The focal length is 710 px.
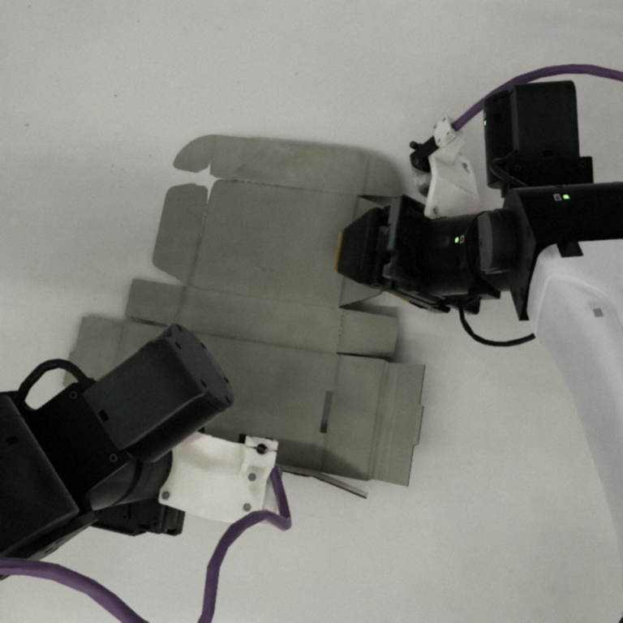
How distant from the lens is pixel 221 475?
18.41 inches

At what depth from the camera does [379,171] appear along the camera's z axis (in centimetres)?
62.5

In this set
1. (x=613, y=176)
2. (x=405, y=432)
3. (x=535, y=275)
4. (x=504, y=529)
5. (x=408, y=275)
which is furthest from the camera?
(x=613, y=176)

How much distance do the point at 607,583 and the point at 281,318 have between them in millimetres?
343

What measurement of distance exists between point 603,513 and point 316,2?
20.43 inches

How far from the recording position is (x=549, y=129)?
426 mm

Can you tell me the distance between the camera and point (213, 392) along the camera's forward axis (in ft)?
1.253

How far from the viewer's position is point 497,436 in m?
0.600

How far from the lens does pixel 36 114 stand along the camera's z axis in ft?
2.171

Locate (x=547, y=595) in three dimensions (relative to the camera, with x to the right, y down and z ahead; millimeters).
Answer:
(192, 231, 580)

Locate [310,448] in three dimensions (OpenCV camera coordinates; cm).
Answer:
(-0.1, 11.3, 59.0)

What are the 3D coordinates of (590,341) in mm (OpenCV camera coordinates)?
(123, 13, 315)

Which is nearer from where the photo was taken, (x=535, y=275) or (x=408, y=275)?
(x=535, y=275)

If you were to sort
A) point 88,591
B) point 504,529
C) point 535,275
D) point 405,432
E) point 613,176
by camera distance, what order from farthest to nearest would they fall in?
point 613,176
point 504,529
point 405,432
point 535,275
point 88,591

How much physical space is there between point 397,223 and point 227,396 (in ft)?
0.610

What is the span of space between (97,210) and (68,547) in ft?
0.966

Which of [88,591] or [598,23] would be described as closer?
[88,591]

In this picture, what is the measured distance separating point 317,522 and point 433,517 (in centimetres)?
9.7

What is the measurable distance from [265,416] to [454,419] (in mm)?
160

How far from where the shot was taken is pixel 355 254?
0.544 meters

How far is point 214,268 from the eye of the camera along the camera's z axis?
62.9 cm

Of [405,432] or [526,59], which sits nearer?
[405,432]

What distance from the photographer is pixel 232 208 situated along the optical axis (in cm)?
63.7
